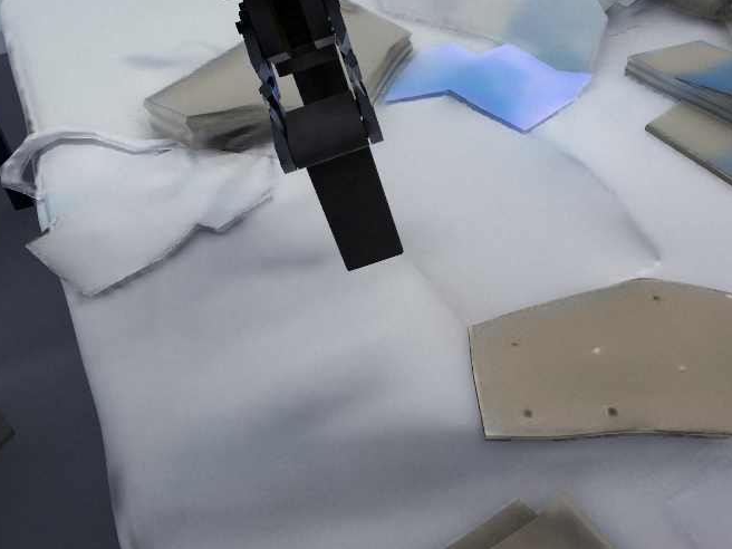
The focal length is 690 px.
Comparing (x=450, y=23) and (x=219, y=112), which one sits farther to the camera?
(x=450, y=23)

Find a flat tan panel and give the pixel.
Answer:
[702, 368]

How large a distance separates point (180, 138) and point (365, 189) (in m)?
0.243

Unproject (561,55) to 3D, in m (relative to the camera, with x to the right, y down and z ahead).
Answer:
(0.146, -0.164, 0.517)

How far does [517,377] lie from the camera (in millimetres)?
333

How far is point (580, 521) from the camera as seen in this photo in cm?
28.0

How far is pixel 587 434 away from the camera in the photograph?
0.314 m

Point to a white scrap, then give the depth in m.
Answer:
[147,222], 0.402 m

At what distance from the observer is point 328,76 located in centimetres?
32.1

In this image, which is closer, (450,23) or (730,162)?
(730,162)

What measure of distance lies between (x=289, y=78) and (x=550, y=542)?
0.331m

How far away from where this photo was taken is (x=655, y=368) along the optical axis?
0.337 m

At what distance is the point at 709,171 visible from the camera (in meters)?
0.440

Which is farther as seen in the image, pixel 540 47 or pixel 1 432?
pixel 1 432

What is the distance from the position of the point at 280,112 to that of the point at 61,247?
219 millimetres

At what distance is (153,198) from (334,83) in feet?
0.508

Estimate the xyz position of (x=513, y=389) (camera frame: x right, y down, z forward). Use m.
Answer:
(0.070, 0.054, 0.328)

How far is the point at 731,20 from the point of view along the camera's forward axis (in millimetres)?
555

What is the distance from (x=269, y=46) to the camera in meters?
0.228
